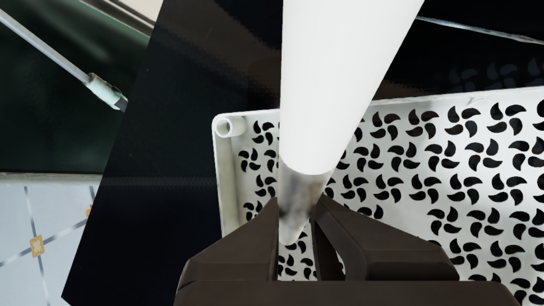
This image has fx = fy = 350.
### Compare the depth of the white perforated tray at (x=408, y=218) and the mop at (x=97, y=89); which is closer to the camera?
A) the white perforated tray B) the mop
A

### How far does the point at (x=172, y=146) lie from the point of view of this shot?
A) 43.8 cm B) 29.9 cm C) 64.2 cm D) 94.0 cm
A

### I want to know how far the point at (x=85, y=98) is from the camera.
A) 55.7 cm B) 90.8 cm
B

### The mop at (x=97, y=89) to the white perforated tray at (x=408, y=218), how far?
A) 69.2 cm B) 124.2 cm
A

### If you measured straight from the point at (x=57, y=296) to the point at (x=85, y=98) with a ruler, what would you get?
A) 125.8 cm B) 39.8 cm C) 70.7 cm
A

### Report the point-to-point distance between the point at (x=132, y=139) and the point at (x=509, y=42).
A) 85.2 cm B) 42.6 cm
B

